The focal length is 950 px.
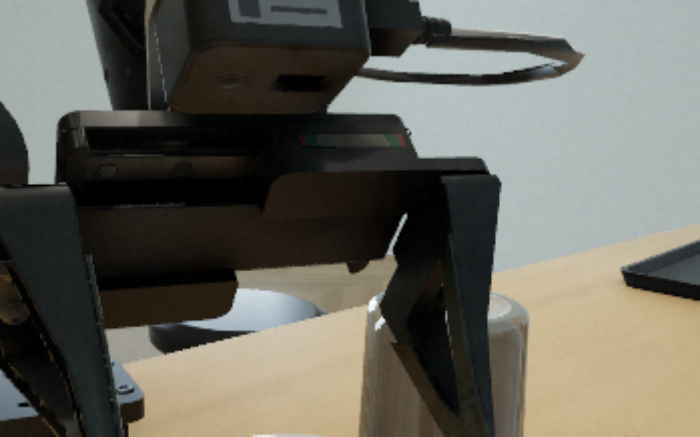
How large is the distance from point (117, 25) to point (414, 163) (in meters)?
0.097

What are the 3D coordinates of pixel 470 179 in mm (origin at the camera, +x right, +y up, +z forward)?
(37, 12, 290)

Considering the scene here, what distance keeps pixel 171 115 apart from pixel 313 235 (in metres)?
0.058

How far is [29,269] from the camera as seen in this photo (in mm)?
235

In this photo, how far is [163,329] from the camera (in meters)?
1.413

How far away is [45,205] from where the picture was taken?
0.241m

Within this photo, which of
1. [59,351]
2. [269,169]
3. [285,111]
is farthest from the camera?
[269,169]

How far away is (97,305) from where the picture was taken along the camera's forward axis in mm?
237

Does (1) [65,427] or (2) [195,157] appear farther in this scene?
(2) [195,157]

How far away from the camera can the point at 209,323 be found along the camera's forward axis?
1409 mm

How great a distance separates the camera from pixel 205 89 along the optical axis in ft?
0.762

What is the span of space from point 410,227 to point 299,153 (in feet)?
0.167

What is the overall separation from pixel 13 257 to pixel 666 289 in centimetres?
62.6

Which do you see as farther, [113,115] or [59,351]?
[113,115]

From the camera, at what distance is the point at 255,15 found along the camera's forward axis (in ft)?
0.700

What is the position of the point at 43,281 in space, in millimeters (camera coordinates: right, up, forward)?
(-72, -16, 235)

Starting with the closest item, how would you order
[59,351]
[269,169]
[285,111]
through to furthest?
[59,351] → [285,111] → [269,169]

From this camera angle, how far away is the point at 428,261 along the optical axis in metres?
0.295

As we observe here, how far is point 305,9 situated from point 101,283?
4.49 inches

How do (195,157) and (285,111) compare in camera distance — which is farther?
(195,157)

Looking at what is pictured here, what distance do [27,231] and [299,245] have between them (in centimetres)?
9.0

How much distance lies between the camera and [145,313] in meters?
0.300

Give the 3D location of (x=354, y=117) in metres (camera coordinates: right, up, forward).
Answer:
(0.002, 0.030, 0.295)
